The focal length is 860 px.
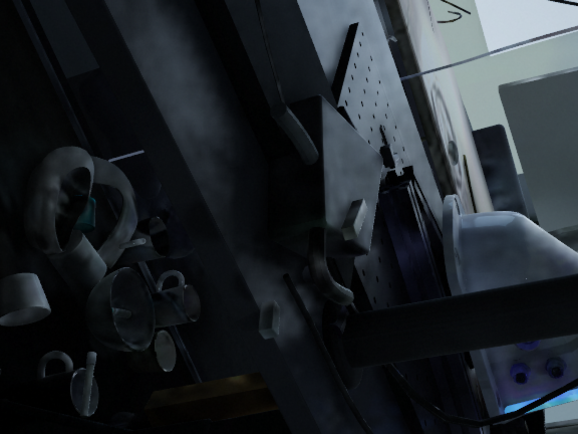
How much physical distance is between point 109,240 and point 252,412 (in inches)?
19.11

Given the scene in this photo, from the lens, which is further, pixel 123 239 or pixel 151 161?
pixel 123 239

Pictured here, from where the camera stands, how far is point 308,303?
52.0 cm

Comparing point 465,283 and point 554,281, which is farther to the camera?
point 465,283

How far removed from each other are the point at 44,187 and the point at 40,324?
0.268m

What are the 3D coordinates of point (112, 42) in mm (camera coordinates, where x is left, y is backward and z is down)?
(77, -376, -76)

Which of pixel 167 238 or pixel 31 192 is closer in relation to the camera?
pixel 31 192

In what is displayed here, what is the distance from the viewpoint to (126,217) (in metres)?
1.868

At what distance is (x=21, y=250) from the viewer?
1.657 meters

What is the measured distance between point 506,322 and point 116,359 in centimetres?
149.0

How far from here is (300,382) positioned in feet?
1.567

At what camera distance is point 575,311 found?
1.620 ft

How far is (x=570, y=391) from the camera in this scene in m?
0.749

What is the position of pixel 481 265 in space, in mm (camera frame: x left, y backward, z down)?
(-162, -728, 41)

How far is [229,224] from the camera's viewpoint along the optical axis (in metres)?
0.436

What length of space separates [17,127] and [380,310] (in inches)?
53.67

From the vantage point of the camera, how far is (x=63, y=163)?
1744 mm
